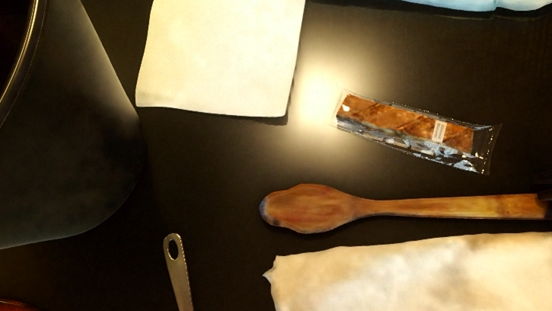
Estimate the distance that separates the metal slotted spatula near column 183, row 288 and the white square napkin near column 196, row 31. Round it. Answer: The distance of the metal slotted spatula near column 183, row 288 from the white square napkin near column 196, row 31 is about 26 centimetres.
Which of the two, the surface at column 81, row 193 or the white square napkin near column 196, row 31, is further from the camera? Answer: Between the surface at column 81, row 193 and the white square napkin near column 196, row 31, the greater distance from the camera belongs to the white square napkin near column 196, row 31.
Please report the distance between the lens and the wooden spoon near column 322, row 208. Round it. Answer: The estimated depth of the wooden spoon near column 322, row 208 from the camera is 45 centimetres.
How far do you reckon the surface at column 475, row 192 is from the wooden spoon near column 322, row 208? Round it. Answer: Taking depth into account, the surface at column 475, row 192 and the wooden spoon near column 322, row 208 are 14 centimetres apart.
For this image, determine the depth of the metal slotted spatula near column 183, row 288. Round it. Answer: As far as I can tell, the metal slotted spatula near column 183, row 288 is 45 centimetres from the camera.
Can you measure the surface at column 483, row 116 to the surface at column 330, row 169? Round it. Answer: Measured point to point, the surface at column 483, row 116 and the surface at column 330, row 169 are 15 centimetres apart.
